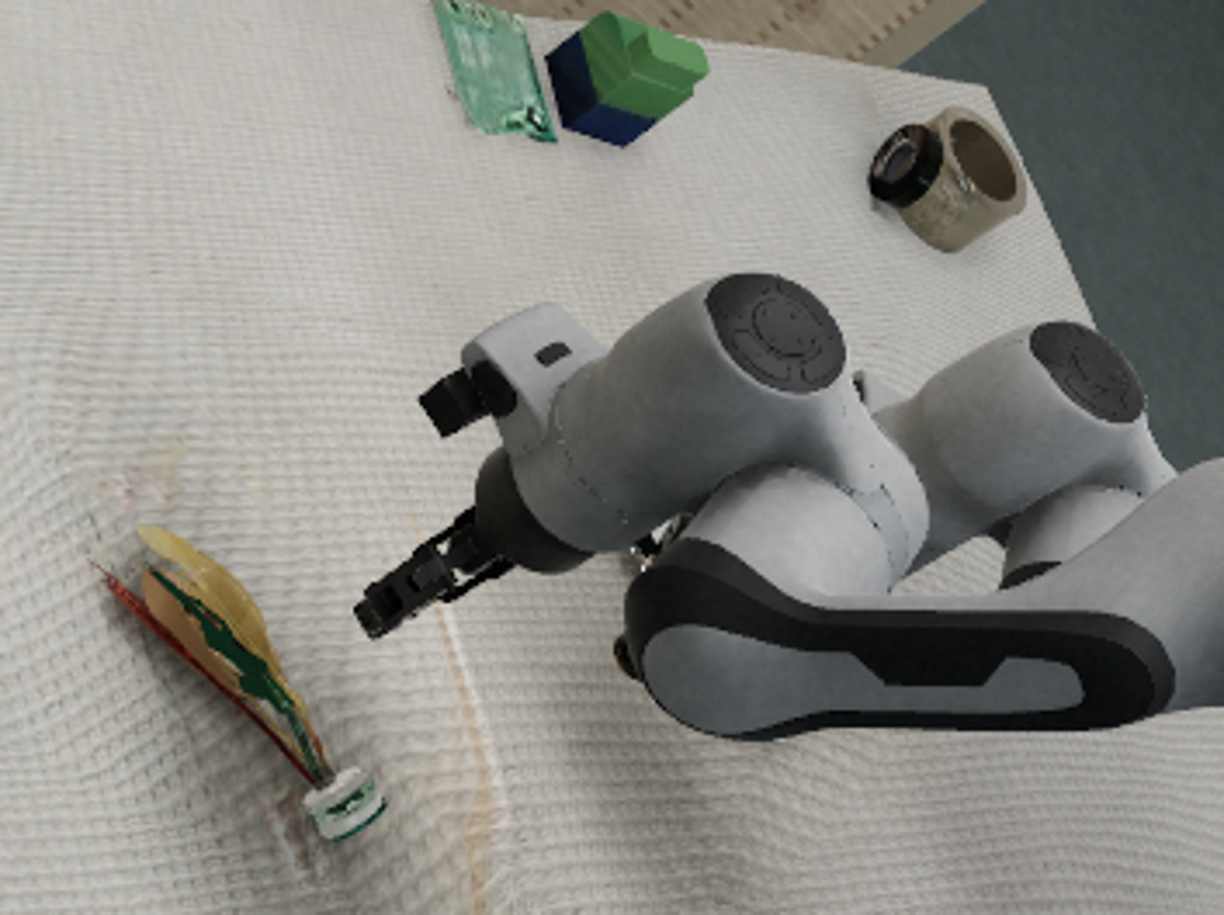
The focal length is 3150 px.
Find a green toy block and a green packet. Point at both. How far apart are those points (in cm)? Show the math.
Green toy block: at (650, 64), depth ≈ 221.1 cm
Green packet: at (501, 74), depth ≈ 223.4 cm
Offset in the image plane ≈ 10.4 cm
Depth offset = 223.4 - 221.1 = 2.3 cm
Total distance = √(offset in the image plane² + depth offset²) = √(10.4² + 2.3²) = 10.7 cm
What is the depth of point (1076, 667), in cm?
136.3
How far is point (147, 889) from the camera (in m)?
1.66
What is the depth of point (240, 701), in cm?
174.8
